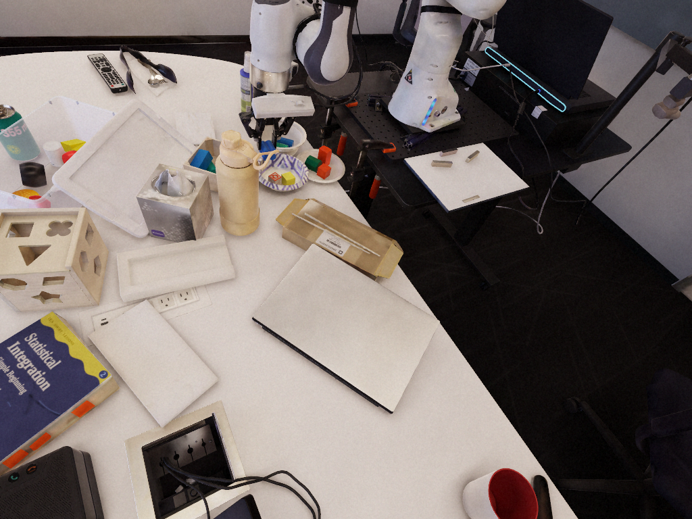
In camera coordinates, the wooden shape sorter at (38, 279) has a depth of 63.3 centimeters.
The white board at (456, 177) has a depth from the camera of 96.3 centimeters.
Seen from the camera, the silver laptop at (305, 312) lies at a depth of 78.0 centimeters.
